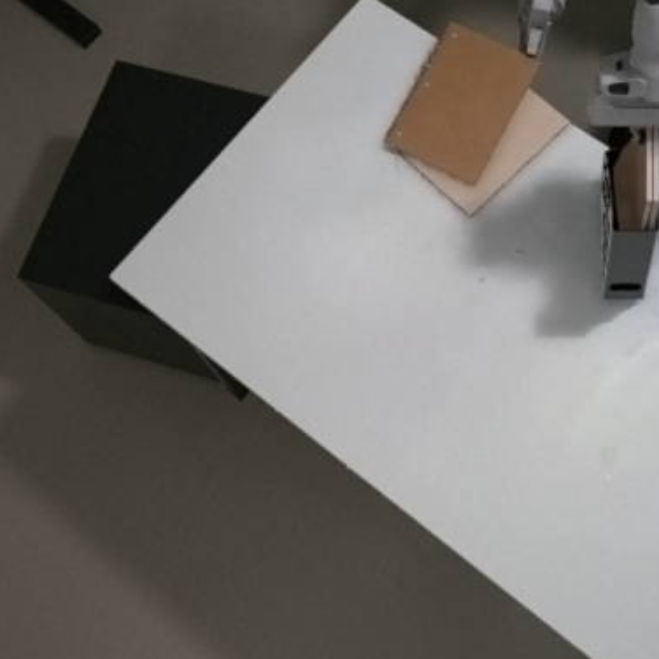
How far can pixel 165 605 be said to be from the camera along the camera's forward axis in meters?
2.90

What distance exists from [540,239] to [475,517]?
20.45 inches

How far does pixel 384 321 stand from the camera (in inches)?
88.65

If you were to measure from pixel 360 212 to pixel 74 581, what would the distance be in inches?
47.16

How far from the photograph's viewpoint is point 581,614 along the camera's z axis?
203.2 cm

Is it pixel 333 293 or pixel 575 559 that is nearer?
pixel 575 559

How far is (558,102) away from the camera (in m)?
3.16

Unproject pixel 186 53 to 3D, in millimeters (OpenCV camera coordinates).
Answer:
(-385, -745, 3386)

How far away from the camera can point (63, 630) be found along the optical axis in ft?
9.59

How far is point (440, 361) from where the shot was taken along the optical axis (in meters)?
2.21

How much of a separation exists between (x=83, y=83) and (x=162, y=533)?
4.110ft

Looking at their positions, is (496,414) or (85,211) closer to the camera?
(496,414)

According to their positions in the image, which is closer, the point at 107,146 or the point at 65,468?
the point at 107,146

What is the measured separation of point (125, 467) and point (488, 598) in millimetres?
909

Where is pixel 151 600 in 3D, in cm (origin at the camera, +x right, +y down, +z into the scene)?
(-40.3, 61.5, 291.1)

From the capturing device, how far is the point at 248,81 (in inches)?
130.99

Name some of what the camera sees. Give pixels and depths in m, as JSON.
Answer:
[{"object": "brown spiral book", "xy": [451, 111], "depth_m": 2.324}, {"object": "spiral notebook", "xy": [524, 134], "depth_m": 2.318}]

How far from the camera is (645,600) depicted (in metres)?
2.02
